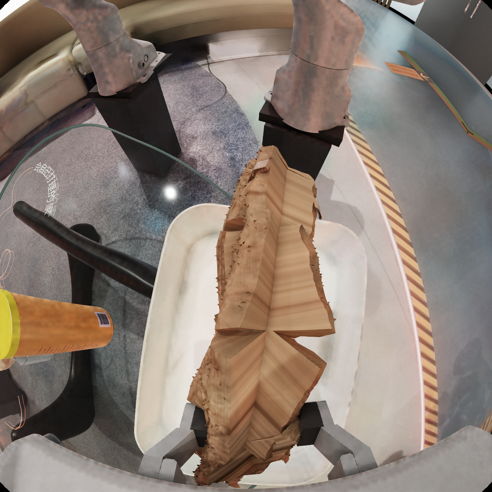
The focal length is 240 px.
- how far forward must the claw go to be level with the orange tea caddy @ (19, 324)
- About 0.034 metres
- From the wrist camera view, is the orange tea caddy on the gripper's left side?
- Yep
